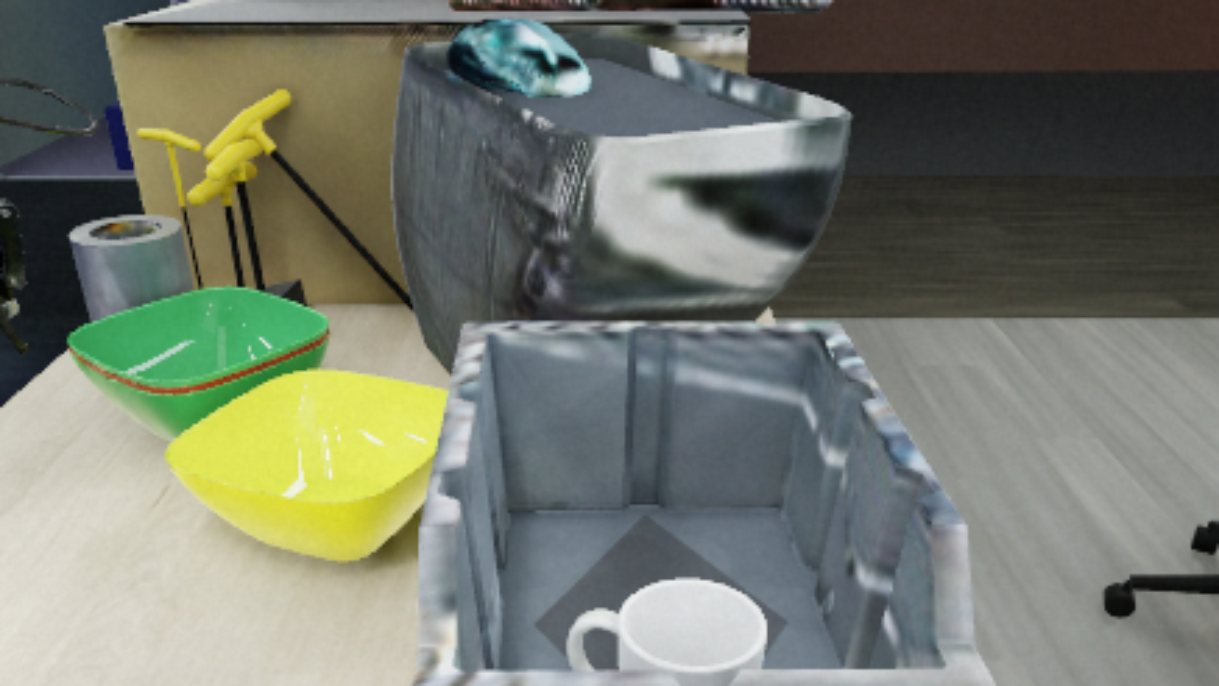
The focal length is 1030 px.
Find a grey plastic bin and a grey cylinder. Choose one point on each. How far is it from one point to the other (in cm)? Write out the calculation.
Grey plastic bin: at (810, 472), depth ~ 75.4 cm
Grey cylinder: at (154, 266), depth ~ 101.5 cm
Offset in the image plane ~ 62.3 cm
Depth offset = 101.5 - 75.4 = 26.1 cm
Total distance = sqrt(offset in the image plane**2 + depth offset**2) = sqrt(62.3**2 + 26.1**2) = 67.5 cm
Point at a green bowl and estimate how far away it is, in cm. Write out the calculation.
Location: (149, 349)
Edge pixels: (97, 365), (303, 306)
Size in pixels = sqrt((303 - 97)**2 + (365 - 306)**2) = 214 px
Real size ~ 19.8 cm
Distance = focal length * real size / size in pixels = 1030 * 19.8 / 214 = 95.3 cm
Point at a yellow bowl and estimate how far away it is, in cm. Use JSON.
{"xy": [252, 464], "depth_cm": 85.8}
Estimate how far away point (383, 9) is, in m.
1.209
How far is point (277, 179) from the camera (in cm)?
120.8
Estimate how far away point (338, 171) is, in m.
1.202
